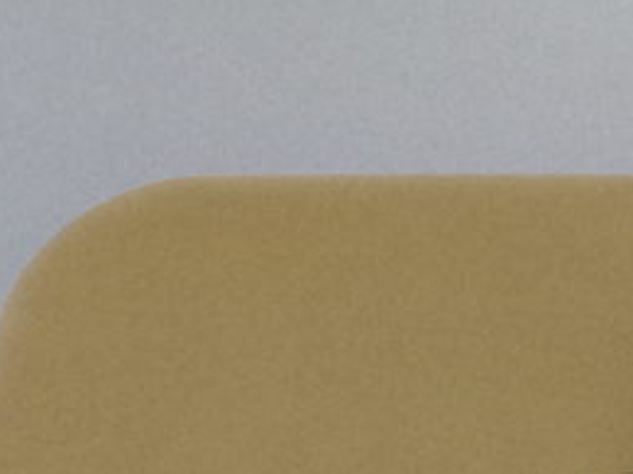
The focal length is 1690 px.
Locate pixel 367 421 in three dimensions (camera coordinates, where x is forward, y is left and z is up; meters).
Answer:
(0.174, -0.005, -0.019)

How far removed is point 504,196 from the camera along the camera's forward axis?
19.7 cm

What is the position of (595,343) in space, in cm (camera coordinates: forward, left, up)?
(17.8, -2.9, -1.1)

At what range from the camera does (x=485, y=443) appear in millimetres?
170

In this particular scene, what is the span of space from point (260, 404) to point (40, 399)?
0.96 inches

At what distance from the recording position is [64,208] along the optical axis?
295 mm

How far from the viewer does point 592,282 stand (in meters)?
0.184

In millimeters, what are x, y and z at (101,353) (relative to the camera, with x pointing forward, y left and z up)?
(187, 23, -13)

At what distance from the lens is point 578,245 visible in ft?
0.619

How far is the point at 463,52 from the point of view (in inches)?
12.72

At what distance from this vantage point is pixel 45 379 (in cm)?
18.7

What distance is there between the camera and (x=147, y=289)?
0.631 ft

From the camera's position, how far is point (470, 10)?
13.12 inches
